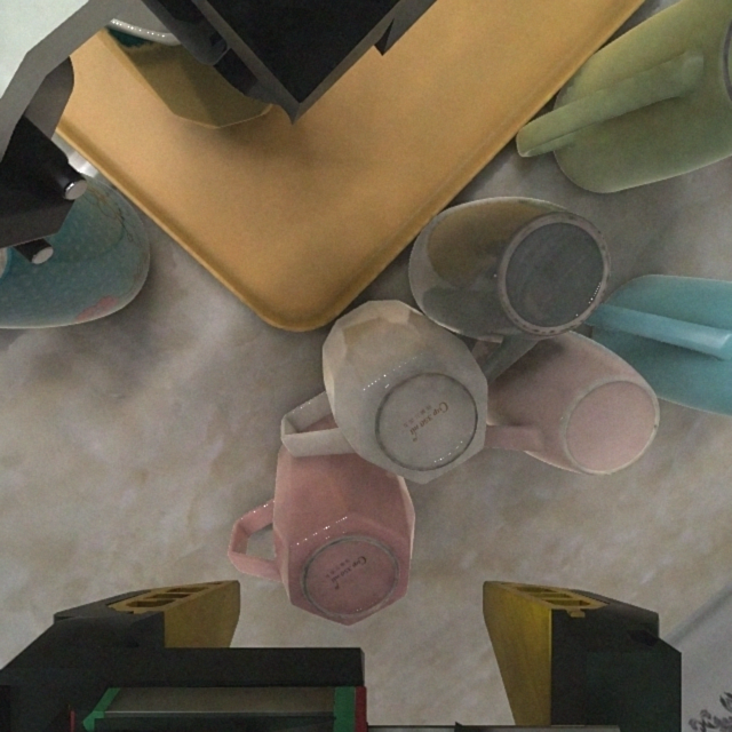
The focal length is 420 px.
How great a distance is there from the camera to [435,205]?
0.841 feet

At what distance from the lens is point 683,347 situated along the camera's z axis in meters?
0.23

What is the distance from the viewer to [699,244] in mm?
297

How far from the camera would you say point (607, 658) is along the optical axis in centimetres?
8.8

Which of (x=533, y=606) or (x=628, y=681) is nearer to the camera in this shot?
(x=628, y=681)

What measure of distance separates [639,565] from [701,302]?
0.827ft

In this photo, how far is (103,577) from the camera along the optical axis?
30.1 centimetres

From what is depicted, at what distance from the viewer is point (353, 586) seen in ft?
0.66

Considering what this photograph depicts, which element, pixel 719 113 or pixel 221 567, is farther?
pixel 221 567

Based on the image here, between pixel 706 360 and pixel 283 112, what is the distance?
0.27 m

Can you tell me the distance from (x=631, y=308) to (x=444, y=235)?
14.4cm

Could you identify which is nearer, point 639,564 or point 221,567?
point 221,567

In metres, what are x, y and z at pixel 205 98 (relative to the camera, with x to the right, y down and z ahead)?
(-0.065, -0.108, 0.170)

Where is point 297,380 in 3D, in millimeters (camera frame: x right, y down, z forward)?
(-46, 10, 284)

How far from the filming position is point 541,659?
0.11m

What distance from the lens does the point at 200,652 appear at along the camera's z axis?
0.269 feet

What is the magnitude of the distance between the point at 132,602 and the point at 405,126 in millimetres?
263

